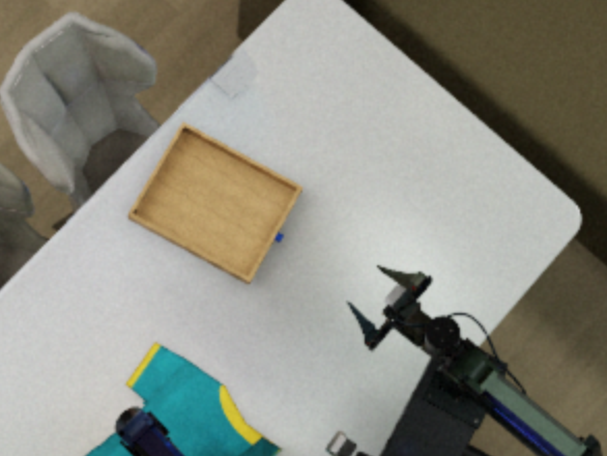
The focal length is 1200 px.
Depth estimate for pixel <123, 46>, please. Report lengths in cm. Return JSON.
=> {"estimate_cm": 245}
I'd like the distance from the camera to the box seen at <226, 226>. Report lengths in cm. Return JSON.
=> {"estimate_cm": 248}
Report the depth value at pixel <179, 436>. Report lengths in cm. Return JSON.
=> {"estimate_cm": 237}
